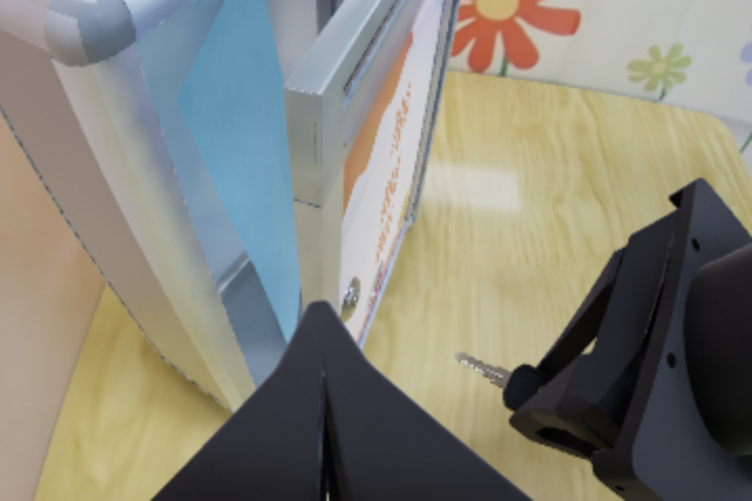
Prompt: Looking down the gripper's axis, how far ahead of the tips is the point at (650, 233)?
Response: 2.7 centimetres

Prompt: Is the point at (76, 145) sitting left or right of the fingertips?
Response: left

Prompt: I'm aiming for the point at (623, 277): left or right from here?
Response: right

